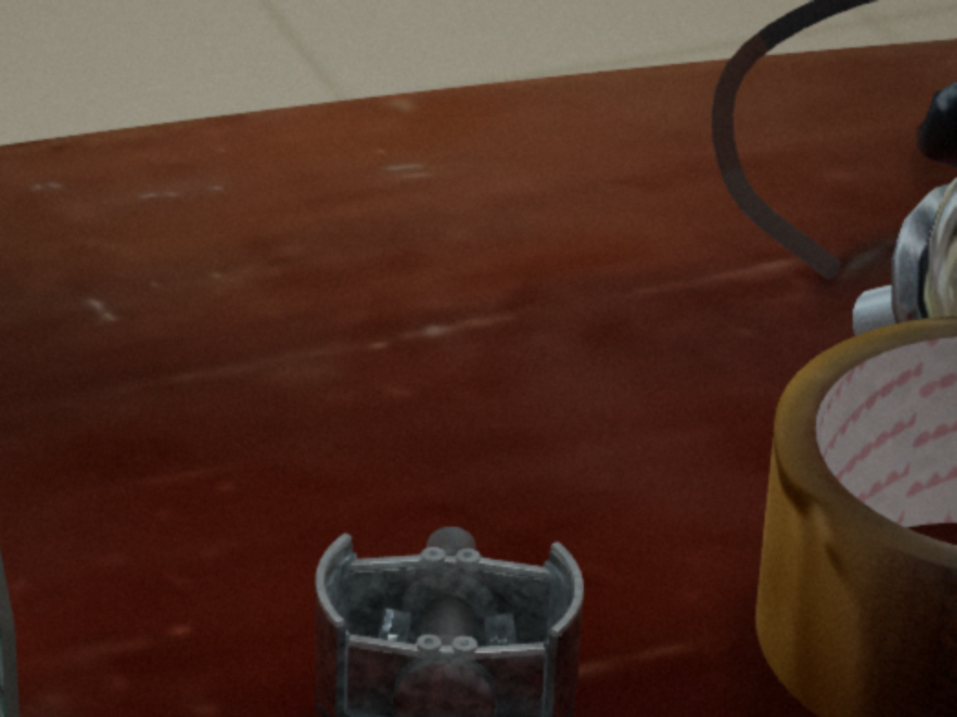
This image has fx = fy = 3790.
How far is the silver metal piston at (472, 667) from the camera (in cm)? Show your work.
Real span ≈ 4.9 cm
Edge pixels: (315, 667), (578, 667)
Span in pixels = 578 - 315 = 263 px
Depth = focal length × real span / span in pixels = 3790 × 4.9 / 263 = 70.6 cm
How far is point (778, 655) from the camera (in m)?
0.740
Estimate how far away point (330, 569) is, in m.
0.711
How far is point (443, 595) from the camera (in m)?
0.718
